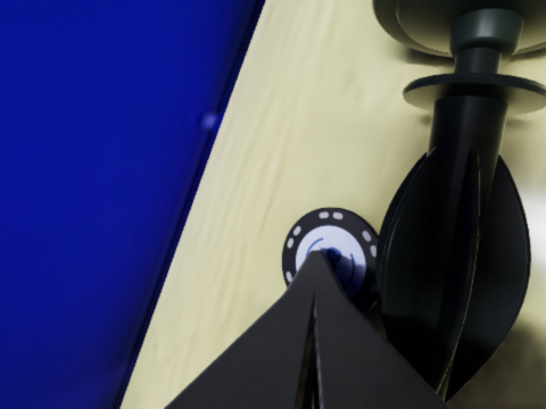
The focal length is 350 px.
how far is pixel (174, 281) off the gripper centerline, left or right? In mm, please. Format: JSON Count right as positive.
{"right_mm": -67}
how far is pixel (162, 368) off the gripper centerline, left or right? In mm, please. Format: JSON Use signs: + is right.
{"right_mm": -74}
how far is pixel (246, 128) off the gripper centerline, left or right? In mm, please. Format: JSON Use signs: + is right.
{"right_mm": -30}
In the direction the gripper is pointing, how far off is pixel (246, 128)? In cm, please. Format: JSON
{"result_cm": 4.9}
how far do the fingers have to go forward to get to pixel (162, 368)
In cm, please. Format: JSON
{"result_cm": 0.6}
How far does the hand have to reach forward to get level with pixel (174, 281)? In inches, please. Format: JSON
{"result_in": 1.1}
